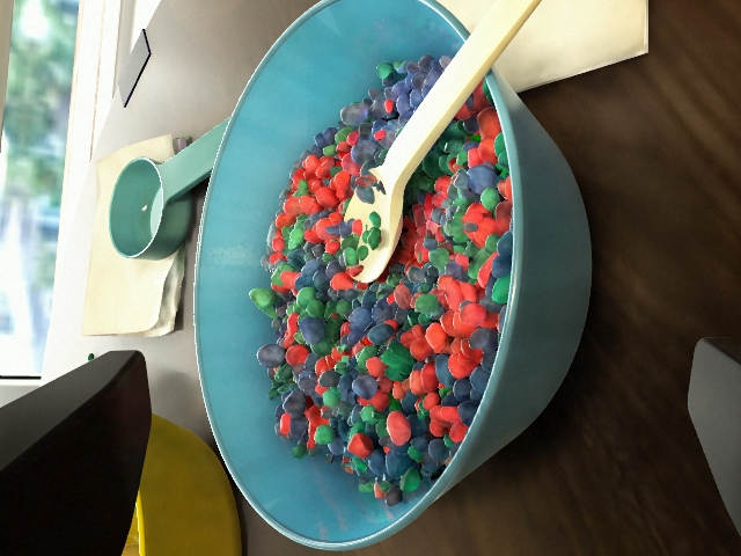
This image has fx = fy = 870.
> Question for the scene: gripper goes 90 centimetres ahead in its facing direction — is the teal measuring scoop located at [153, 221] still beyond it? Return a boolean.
false
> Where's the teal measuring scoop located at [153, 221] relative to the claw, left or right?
left
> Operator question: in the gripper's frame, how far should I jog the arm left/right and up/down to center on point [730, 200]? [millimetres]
right by 95 millimetres; down by 16 millimetres
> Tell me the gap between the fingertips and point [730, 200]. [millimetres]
about 159 millimetres
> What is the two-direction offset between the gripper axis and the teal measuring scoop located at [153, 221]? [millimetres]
left by 127 millimetres; down by 114 millimetres
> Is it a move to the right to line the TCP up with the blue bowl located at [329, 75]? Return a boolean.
false
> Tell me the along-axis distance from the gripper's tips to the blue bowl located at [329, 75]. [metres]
about 0.223 metres
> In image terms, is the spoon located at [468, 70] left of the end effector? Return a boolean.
false
